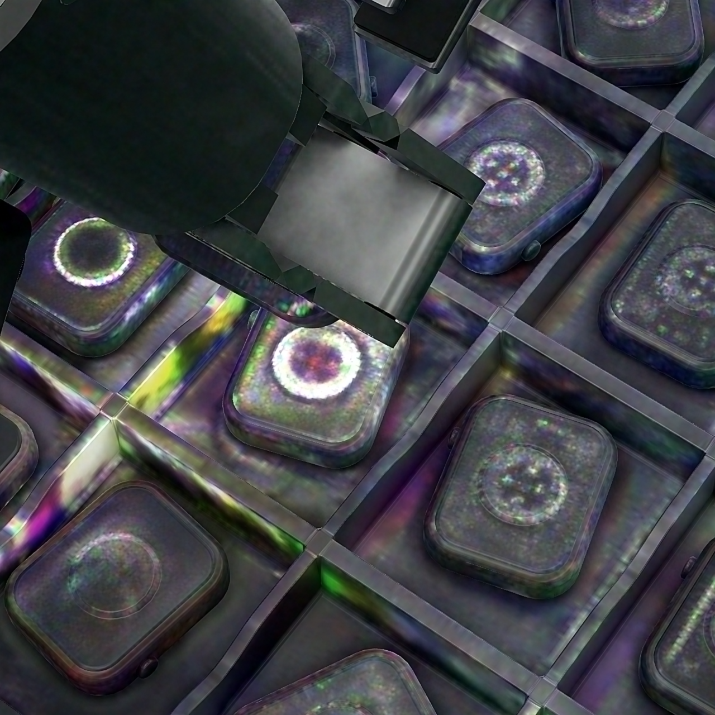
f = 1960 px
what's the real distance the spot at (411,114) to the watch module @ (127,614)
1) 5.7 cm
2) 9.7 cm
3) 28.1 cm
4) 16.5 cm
4
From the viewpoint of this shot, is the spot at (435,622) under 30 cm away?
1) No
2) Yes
1
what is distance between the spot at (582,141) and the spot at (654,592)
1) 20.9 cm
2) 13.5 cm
2
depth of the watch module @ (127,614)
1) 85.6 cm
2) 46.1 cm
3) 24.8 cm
2
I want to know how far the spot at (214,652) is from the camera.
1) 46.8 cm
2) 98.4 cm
1
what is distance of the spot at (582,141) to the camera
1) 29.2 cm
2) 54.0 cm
2
